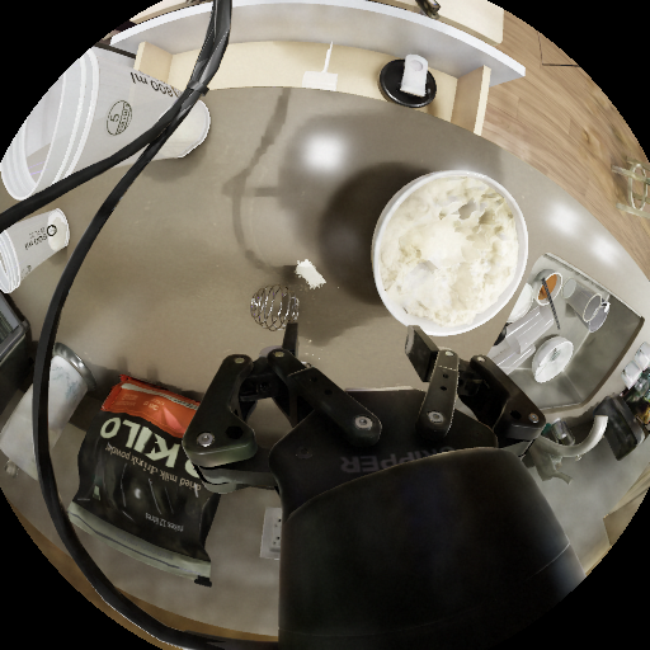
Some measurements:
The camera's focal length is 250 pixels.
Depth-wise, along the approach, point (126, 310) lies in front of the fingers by 0.149 m.
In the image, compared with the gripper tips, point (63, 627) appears lower.
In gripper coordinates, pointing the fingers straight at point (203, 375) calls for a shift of 0.216 m left and 0.161 m down.
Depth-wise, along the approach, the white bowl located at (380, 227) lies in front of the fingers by 0.042 m.
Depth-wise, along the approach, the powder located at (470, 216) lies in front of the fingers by 0.046 m.
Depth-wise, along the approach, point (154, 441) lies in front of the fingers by 0.059 m.
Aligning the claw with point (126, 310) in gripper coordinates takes 0.325 m left and 0.032 m down.
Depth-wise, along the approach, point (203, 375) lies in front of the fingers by 0.166 m.
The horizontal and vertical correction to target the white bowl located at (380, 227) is 0.026 m right and 0.068 m up.
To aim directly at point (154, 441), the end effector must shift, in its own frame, down.
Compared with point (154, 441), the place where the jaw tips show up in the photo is higher.
